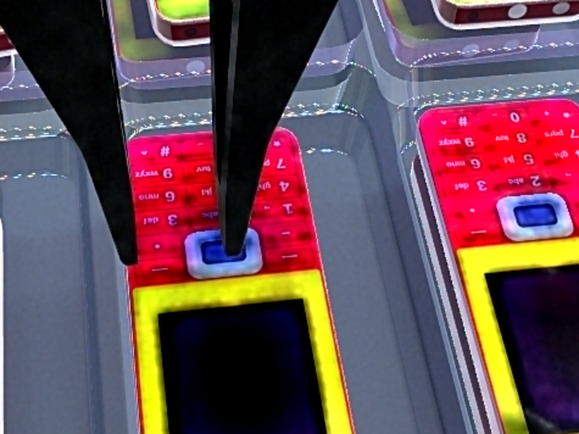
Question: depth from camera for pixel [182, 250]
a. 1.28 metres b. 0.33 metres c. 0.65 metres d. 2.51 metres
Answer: b

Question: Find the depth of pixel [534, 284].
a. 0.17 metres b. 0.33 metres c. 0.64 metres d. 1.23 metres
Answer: b

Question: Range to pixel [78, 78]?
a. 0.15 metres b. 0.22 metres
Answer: b

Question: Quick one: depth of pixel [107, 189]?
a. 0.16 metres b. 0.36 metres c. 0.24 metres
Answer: c

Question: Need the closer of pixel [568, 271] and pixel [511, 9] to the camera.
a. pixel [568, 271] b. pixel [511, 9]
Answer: a

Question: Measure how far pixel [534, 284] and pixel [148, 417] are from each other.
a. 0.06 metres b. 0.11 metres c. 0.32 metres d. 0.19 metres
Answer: b

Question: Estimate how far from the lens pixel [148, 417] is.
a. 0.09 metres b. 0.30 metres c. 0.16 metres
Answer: b

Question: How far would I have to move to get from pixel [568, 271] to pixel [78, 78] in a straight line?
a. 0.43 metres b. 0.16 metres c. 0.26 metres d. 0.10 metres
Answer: b

